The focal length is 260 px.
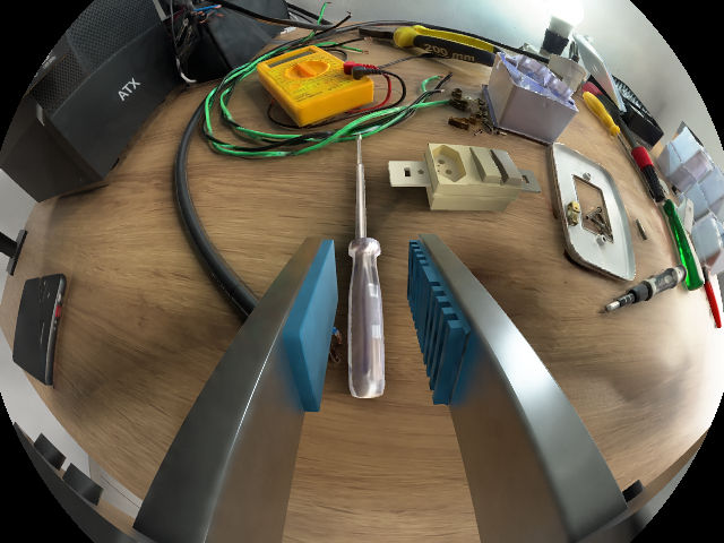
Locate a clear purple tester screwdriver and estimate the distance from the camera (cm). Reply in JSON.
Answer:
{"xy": [373, 385], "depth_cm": 10.9}

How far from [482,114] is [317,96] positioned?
0.491 ft

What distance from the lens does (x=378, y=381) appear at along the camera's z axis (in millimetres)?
111

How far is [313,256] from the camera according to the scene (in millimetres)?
66

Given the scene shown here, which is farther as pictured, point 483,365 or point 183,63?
point 183,63

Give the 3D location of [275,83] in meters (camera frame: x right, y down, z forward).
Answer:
(-0.078, -0.169, 0.185)

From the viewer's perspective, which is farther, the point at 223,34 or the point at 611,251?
the point at 223,34

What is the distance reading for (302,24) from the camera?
0.656 feet

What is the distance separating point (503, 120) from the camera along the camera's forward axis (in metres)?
0.180

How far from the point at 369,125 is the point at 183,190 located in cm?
15.2

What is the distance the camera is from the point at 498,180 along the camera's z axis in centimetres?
13.0

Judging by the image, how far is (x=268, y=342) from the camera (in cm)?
3.5

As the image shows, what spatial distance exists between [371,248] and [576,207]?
6.42 inches

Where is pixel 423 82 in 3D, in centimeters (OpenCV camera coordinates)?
(6.2, -19.2, 21.3)

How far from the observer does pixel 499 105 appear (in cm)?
18.2

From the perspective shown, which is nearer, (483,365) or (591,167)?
(483,365)

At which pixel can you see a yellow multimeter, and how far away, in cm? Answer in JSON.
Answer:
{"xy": [324, 79], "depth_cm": 18.0}

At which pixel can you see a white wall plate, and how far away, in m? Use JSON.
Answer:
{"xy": [602, 253], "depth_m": 0.144}

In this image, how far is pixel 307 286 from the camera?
52 mm

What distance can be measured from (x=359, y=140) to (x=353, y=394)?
0.163m

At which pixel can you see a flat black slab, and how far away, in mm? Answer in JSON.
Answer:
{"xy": [63, 283], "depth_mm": 140}
